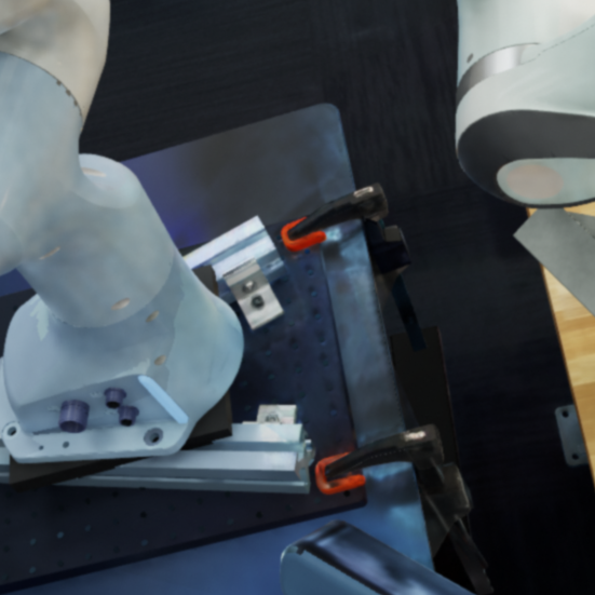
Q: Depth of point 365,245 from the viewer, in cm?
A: 119
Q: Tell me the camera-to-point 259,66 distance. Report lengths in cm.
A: 243
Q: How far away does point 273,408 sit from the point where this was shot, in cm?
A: 109
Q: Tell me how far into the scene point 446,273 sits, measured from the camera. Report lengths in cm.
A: 205
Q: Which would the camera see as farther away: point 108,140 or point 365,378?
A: point 108,140
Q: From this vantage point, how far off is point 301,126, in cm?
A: 129
